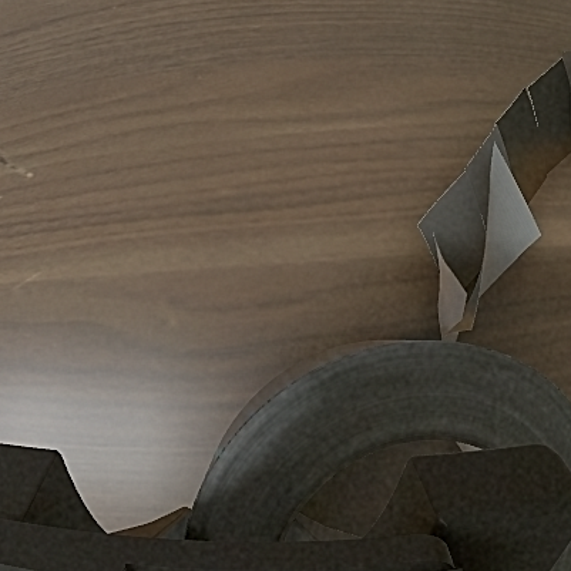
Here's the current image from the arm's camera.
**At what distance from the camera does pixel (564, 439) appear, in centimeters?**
The depth is 12.6 centimeters.

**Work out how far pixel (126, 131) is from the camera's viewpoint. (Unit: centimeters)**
Estimated at 20.0 centimeters.

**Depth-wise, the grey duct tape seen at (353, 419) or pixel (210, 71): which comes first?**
The grey duct tape seen at (353, 419), it seems.

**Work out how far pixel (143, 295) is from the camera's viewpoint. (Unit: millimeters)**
The depth is 187 millimeters.

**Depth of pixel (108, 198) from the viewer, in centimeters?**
Close to 19.4 centimeters.

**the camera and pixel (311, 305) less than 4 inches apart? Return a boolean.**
False

